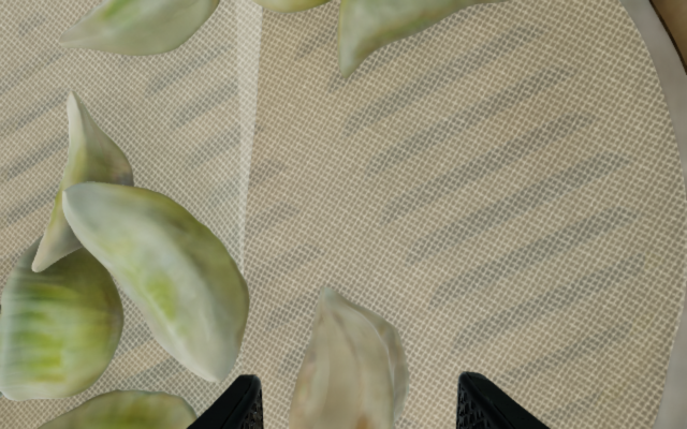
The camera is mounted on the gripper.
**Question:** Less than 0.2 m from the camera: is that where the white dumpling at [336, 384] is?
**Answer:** yes

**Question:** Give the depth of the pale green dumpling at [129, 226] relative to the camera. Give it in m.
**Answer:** ~0.112 m

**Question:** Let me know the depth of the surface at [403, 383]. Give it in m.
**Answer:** ~0.117 m

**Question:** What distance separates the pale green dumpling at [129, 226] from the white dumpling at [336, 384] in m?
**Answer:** ~0.066 m

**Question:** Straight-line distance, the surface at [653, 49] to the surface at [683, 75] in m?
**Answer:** ~0.010 m

